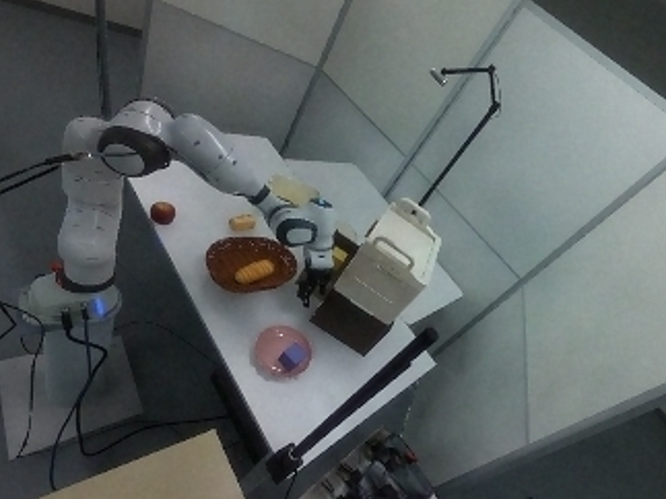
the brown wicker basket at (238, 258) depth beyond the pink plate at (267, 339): 0.20 m
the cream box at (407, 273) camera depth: 1.08 m
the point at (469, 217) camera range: 1.94 m
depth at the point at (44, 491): 1.36 m
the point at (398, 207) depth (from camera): 1.34 m
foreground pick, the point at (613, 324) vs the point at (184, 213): The point at (613, 324)
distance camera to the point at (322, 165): 2.26 m
